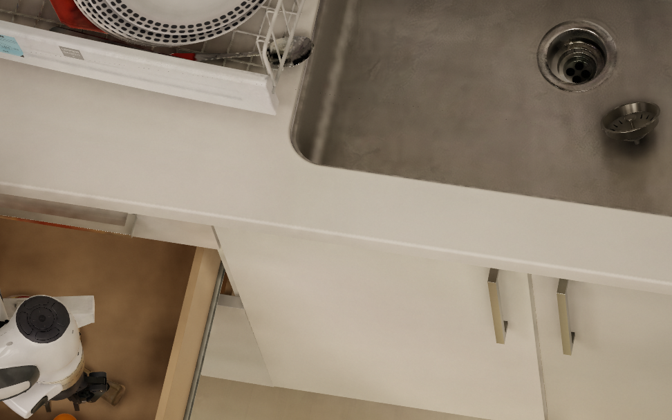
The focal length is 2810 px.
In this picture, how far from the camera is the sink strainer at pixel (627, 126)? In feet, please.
13
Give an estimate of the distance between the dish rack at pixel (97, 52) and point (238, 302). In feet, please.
2
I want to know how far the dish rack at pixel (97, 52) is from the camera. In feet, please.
12
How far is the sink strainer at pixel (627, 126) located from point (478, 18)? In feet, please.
1
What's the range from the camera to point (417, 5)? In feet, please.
13
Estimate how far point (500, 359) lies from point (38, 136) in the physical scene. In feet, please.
3
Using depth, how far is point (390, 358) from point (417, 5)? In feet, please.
2
